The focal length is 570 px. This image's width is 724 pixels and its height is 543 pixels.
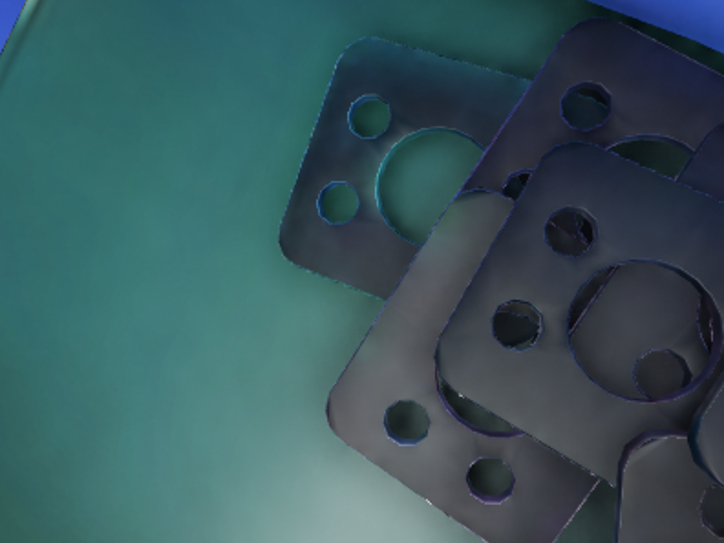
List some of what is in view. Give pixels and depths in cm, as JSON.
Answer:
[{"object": "dark grey face plate", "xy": [445, 92], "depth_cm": 11.7}]

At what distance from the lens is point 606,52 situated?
10.8cm

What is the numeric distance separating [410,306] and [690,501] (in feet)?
0.184

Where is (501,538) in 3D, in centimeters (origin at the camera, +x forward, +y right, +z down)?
(11.1, 2.7, 5.2)

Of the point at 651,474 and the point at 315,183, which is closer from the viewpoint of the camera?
the point at 651,474

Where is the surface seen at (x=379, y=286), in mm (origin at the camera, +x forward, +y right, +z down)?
(120, 4, 3)

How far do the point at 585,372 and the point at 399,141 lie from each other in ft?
0.189

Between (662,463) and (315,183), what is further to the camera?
(315,183)

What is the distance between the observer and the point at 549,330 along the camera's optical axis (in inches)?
4.02

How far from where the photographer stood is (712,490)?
94mm

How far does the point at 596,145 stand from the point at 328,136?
5.3cm

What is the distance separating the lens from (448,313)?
11.1 centimetres

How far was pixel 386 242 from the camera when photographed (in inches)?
4.71

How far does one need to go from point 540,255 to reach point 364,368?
0.040 metres

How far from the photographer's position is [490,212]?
10.9cm

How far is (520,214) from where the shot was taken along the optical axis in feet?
0.345

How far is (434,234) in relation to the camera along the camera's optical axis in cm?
11.2
